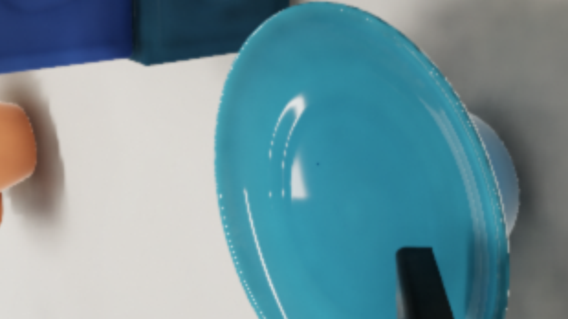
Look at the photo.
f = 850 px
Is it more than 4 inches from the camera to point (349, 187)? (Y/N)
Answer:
Y
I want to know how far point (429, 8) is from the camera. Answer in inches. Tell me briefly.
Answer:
Around 8.9 inches.
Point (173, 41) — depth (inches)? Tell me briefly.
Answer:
It's about 9.8 inches away.
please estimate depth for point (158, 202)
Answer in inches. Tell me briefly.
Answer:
14.4 inches from the camera.
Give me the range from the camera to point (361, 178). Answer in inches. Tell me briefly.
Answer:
Looks like 7.6 inches.
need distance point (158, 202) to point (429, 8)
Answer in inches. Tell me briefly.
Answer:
Somewhere around 7.0 inches.
